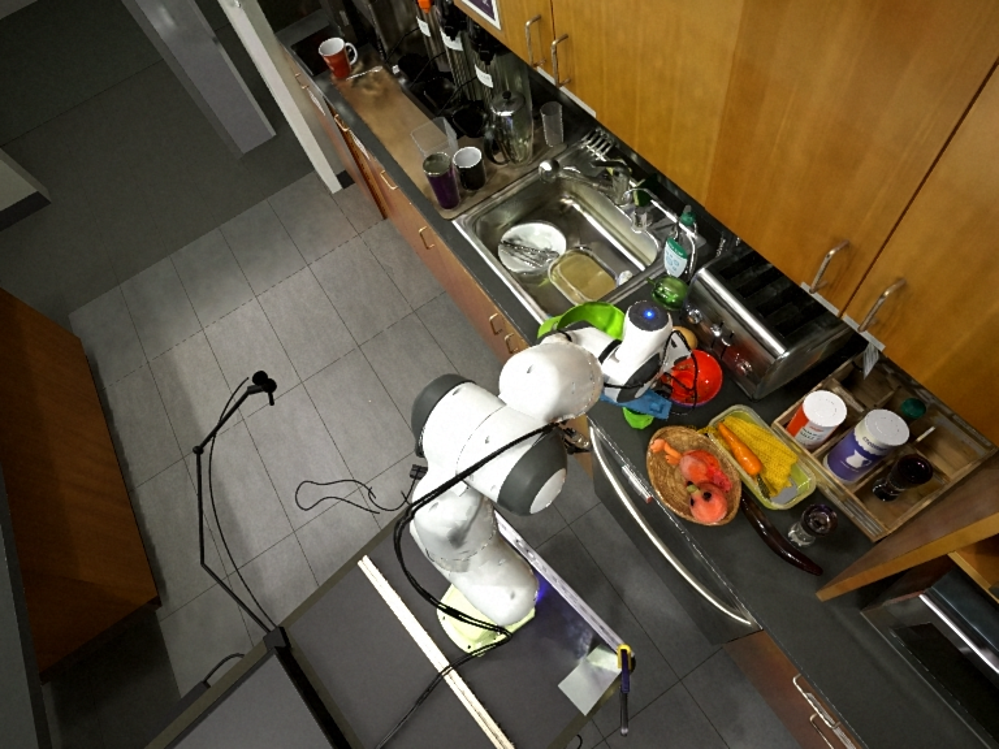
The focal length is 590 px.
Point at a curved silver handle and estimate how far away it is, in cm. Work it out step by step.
Position in the image: (697, 572)
Edge pixels: (590, 459), (737, 637)
Size in the image = sqrt((737 - 590)^2 + (637 - 459)^2) = 231 px
Physical size: about 59.1 cm
Distance = focal length * physical size / size in the image = 590 * 59.1 / 231 = 150.9 cm
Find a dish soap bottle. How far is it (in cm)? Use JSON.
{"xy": [678, 249], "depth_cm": 144.8}
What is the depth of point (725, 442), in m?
1.284
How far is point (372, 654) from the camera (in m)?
1.273
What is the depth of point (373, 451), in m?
2.444
